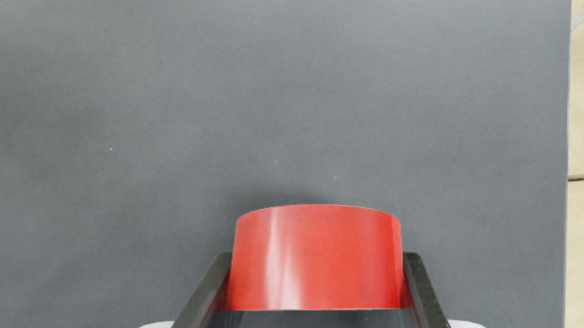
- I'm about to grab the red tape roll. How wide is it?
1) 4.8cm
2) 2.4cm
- 2
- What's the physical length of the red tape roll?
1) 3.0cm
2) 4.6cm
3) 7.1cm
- 2
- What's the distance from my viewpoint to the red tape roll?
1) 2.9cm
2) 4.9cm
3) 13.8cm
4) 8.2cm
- 4
